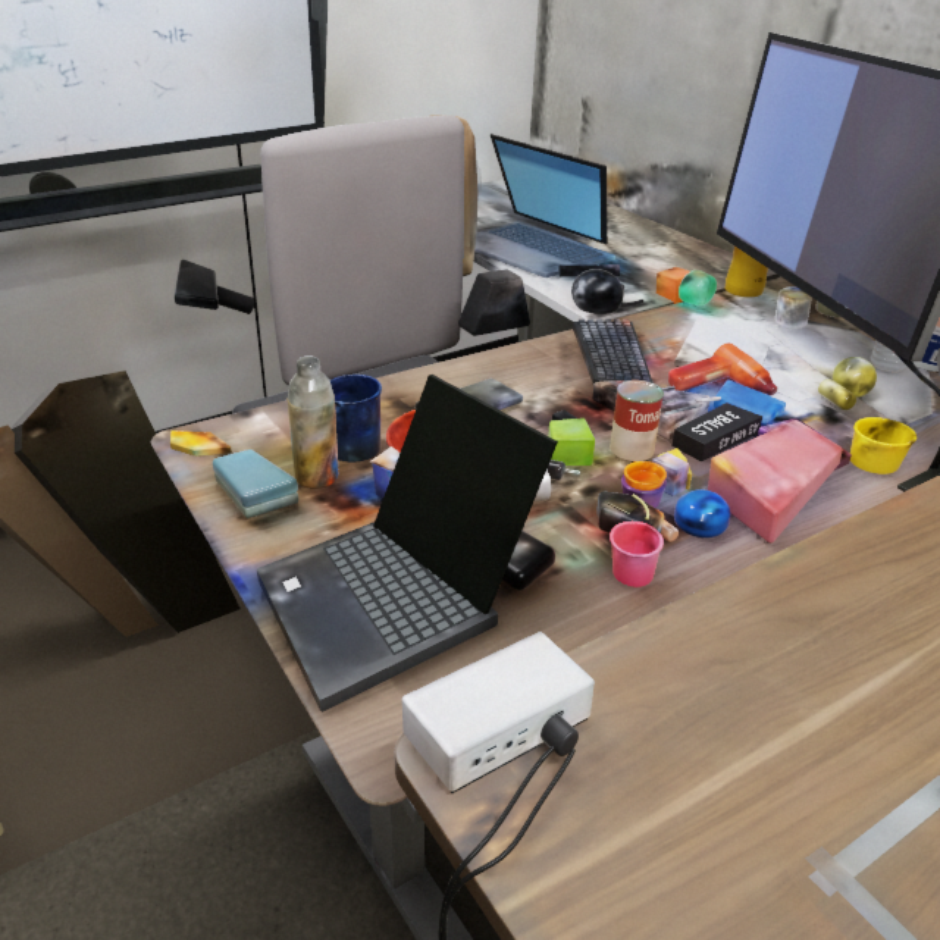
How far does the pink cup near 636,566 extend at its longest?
80 mm
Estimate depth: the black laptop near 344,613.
1008 mm
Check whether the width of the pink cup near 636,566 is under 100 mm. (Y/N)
Y
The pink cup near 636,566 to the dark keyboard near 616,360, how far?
574 mm
